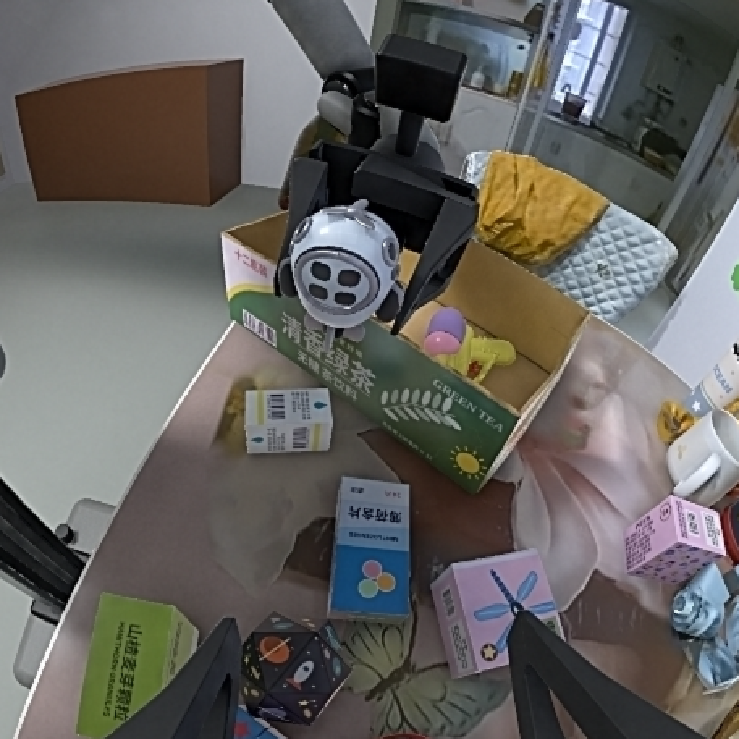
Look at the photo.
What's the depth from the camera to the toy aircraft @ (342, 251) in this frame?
That's 172 mm.

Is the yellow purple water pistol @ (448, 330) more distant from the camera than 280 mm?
yes

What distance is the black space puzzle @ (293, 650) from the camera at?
I'd say 182 mm.

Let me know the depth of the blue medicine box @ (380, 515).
About 285 mm.

